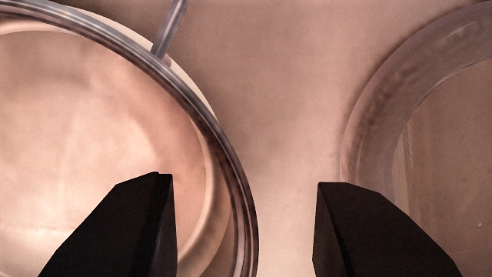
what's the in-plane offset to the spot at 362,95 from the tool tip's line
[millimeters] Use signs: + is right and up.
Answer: [+28, +21]
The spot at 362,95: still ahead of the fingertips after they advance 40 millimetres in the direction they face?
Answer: no
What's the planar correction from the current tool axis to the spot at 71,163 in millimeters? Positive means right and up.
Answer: [-47, +5]
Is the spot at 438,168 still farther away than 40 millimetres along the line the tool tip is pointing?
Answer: yes
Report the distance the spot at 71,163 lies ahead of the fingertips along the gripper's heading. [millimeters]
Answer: 23
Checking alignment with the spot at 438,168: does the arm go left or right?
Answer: right
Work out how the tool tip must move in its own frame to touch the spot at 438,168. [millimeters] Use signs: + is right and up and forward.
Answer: [+80, -34, +92]
